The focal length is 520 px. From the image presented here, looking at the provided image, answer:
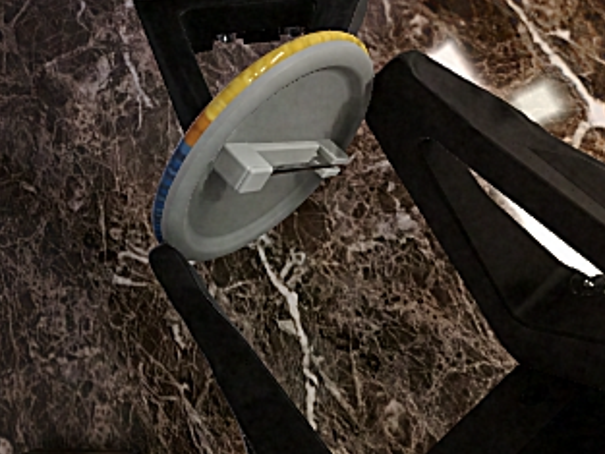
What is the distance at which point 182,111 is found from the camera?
0.127 meters

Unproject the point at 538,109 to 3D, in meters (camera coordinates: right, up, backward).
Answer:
(0.142, 0.073, -0.350)

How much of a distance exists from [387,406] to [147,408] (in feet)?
0.468

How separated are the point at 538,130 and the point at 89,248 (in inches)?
12.06

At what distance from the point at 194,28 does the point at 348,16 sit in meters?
0.043

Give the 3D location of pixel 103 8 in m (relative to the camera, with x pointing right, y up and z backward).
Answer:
(-0.148, 0.161, -0.367)

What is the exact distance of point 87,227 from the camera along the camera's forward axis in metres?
0.331

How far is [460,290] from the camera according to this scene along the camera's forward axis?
0.325 m

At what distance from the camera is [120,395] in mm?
308

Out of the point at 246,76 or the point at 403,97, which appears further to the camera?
the point at 403,97

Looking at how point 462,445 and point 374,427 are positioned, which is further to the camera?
point 374,427

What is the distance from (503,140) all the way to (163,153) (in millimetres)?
295

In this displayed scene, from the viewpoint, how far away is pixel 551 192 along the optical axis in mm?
75

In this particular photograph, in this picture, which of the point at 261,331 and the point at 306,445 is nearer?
the point at 306,445

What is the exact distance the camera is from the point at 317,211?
33.5 centimetres

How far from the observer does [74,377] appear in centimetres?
31.0

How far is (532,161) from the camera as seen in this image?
0.248ft
